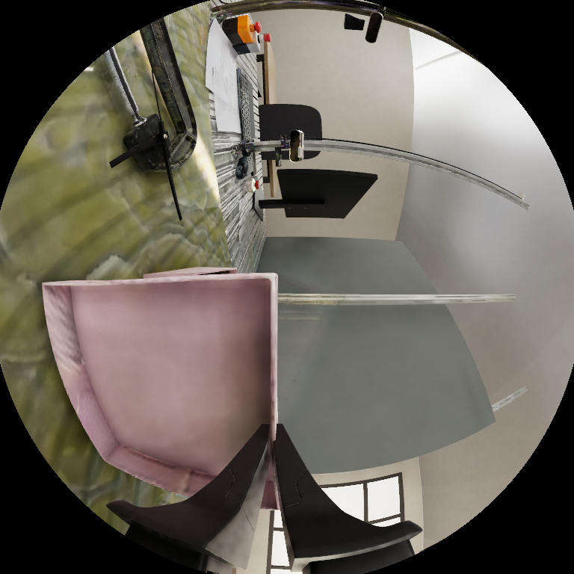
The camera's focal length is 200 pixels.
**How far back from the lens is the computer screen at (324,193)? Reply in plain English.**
The camera is 28.9 inches from the computer screen at (324,193).

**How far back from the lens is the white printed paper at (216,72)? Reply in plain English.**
The camera is 9.9 inches from the white printed paper at (216,72).

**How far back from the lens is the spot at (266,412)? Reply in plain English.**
The camera is 3.8 inches from the spot at (266,412).

